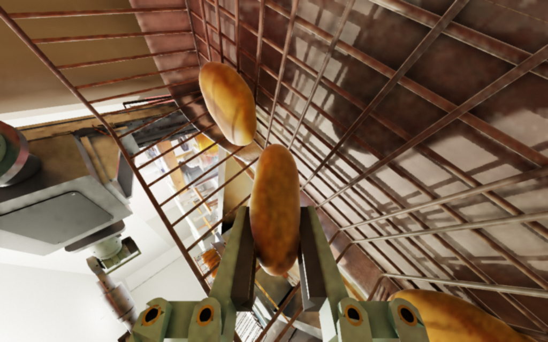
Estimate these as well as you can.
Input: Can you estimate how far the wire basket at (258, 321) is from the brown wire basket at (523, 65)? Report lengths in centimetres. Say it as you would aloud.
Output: one hundred twelve centimetres
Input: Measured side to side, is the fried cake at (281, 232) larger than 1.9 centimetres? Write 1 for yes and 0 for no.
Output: 1
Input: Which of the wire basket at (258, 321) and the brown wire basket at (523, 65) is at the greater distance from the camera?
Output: the wire basket
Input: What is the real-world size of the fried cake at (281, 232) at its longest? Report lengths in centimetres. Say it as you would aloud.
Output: eight centimetres
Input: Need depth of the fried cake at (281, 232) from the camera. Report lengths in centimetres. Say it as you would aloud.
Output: eight centimetres
